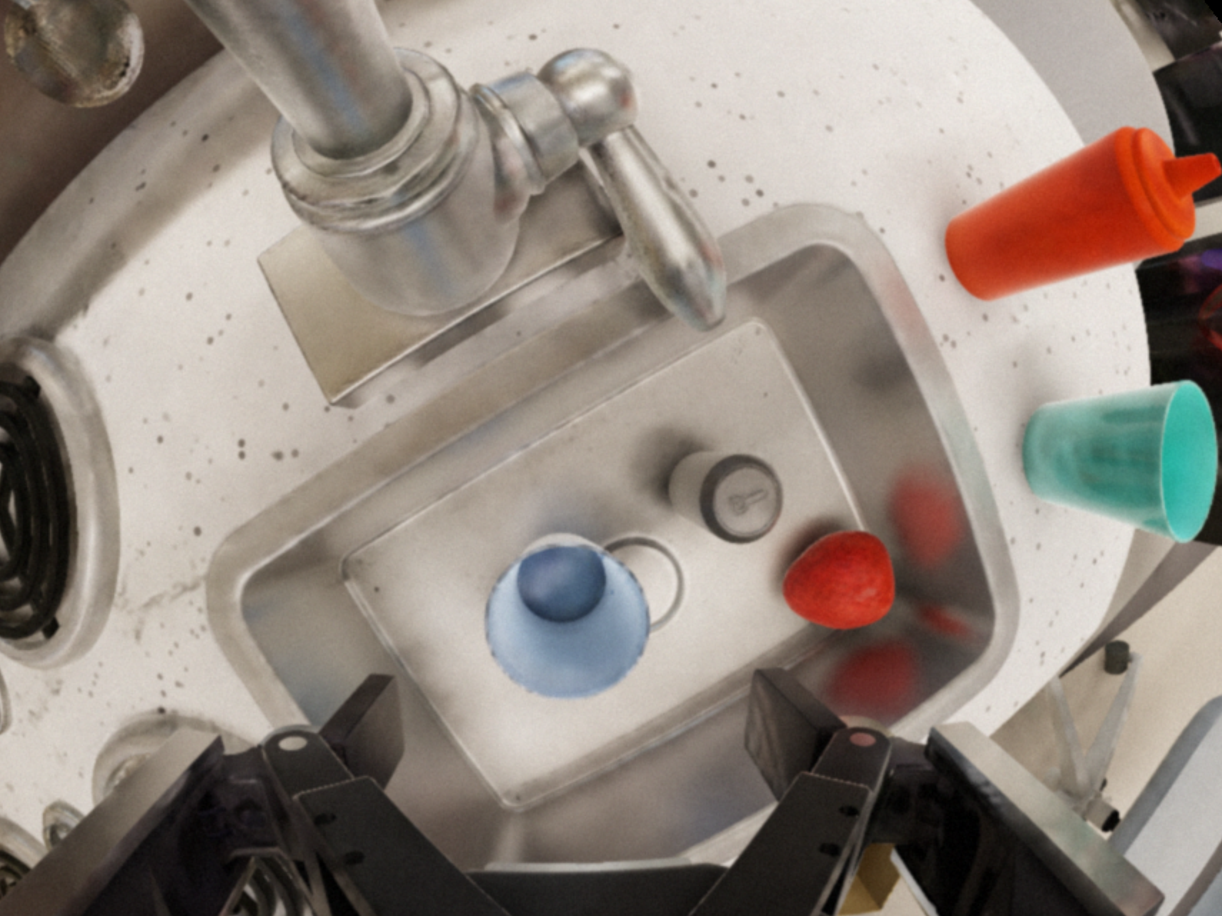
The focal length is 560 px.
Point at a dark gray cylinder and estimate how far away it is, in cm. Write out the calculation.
Location: (742, 510)
Edges: (723, 539), (728, 453)
Size in the image = sqrt((728 - 723)^2 + (539 - 453)^2) = 86 px
Actual size ≈ 2.7 cm
Depth = focal length * actual size / size in the image = 560 * 2.7 / 86 = 17.6 cm
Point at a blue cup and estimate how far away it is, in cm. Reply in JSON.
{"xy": [563, 583], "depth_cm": 22.2}
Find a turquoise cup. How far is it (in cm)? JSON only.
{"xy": [1092, 443], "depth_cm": 11.7}
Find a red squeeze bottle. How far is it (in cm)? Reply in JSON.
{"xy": [1006, 232], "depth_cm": 11.5}
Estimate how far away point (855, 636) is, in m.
0.218
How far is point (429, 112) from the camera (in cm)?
7.3
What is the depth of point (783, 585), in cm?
21.4
